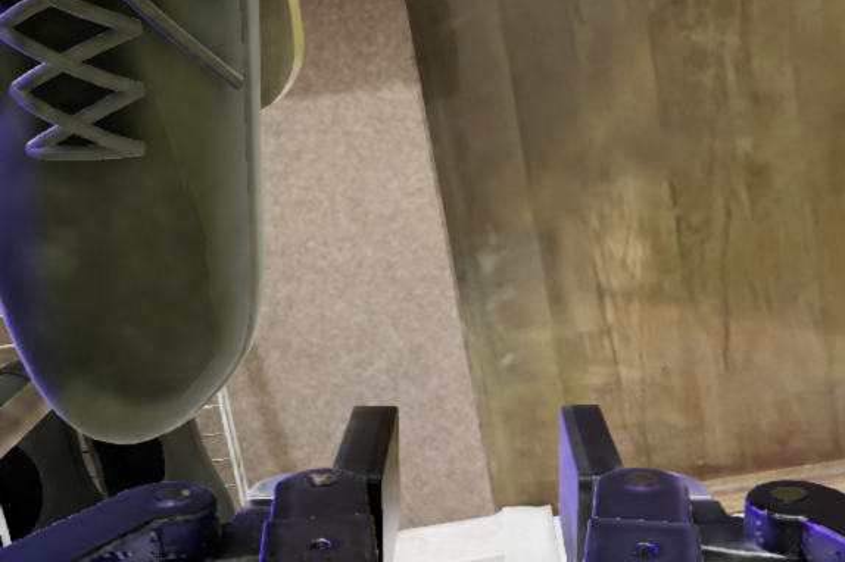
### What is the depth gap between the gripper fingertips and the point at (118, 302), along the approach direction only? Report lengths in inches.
4.8

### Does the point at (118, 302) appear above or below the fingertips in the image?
above

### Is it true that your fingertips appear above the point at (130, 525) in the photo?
yes

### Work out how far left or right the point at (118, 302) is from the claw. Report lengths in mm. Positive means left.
+106

